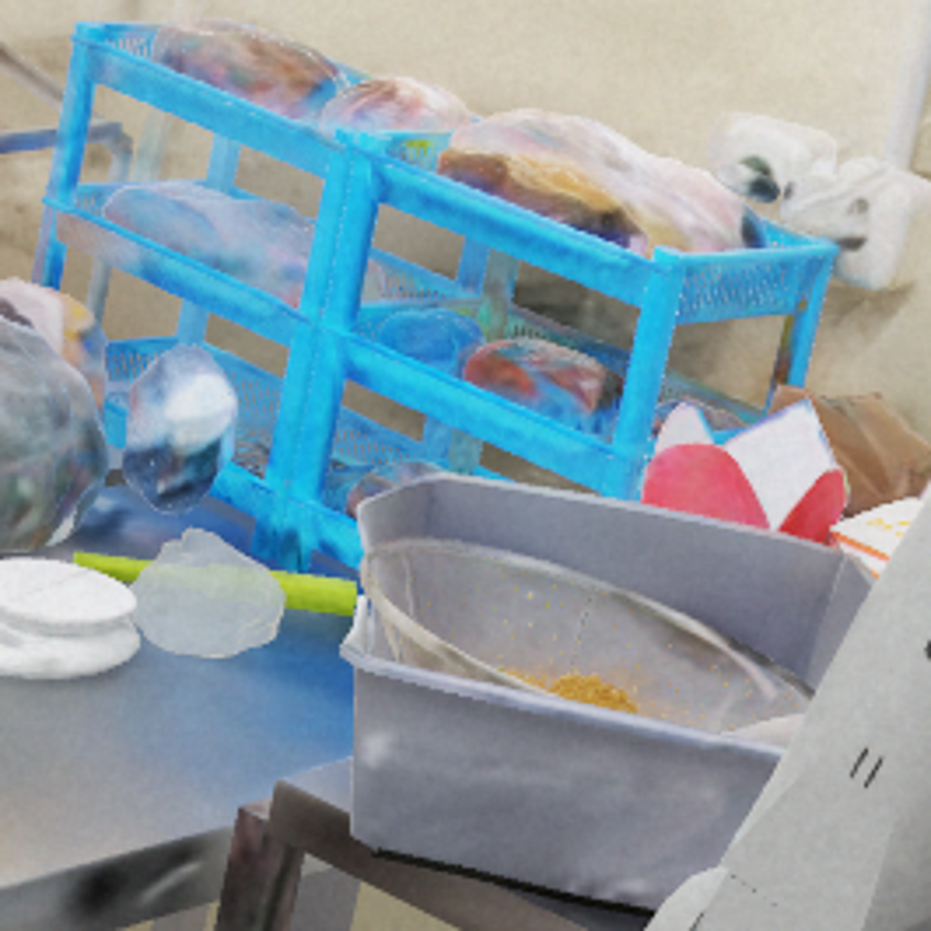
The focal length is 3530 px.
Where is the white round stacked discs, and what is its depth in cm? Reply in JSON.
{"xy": [54, 621], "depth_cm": 230.2}
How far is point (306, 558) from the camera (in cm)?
258.8
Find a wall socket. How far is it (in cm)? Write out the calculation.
Pixel: (757, 155)
Edge pixels: (707, 149), (923, 248)
Apparent size = sqrt((923 - 707)^2 + (248 - 149)^2) = 238 px
Actual size: about 17.9 cm
Depth = focal length * actual size / apparent size = 3530 * 17.9 / 238 = 265.5 cm
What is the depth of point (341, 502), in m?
2.629
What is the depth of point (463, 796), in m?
1.922
